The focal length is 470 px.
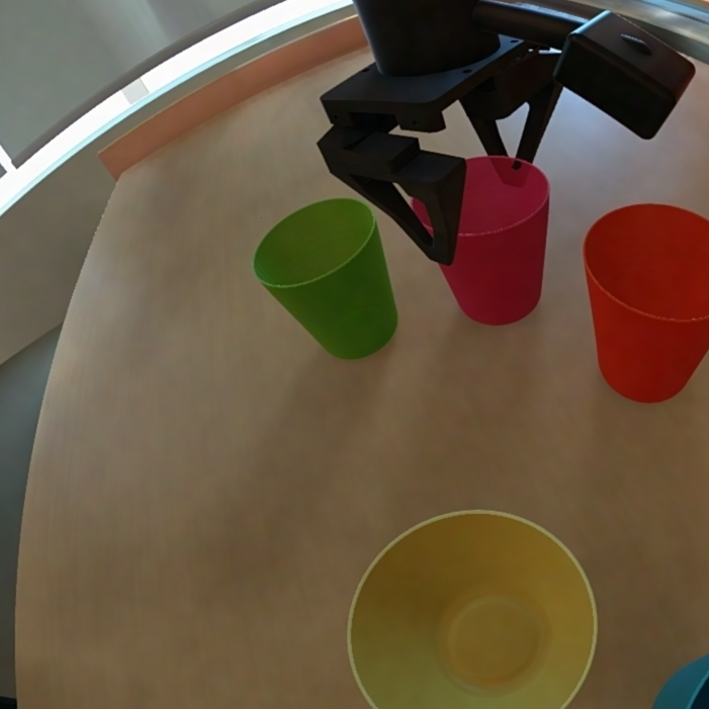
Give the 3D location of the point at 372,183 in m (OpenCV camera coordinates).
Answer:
(0.008, -0.081, 0.214)

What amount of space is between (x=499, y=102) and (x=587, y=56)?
0.058 meters

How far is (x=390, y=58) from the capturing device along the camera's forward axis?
16.9 cm

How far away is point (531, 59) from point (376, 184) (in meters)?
0.098

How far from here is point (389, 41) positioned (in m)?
0.162

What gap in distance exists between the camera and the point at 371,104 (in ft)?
0.551

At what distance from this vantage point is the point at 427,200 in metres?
0.183

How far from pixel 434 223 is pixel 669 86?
117 millimetres

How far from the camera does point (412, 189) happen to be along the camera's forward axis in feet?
0.590

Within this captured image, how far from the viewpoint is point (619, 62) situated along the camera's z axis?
0.113 meters

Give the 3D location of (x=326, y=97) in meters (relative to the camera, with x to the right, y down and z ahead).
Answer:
(-0.013, -0.113, 0.186)

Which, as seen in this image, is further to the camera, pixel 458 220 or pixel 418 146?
pixel 458 220

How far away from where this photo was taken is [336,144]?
0.192m

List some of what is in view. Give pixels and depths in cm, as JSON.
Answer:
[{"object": "yellow plastic cup", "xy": [463, 627], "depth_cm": 18.9}, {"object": "green plastic cup", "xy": [325, 249], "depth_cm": 31.3}, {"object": "pink plastic cup", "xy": [509, 217], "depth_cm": 28.3}, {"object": "red plastic cup", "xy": [639, 255], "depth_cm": 21.5}]

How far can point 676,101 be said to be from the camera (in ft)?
0.359

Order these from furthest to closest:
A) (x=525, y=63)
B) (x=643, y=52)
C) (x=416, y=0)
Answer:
(x=525, y=63), (x=416, y=0), (x=643, y=52)

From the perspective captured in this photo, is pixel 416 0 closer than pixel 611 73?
No

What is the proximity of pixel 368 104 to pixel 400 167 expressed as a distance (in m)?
0.029
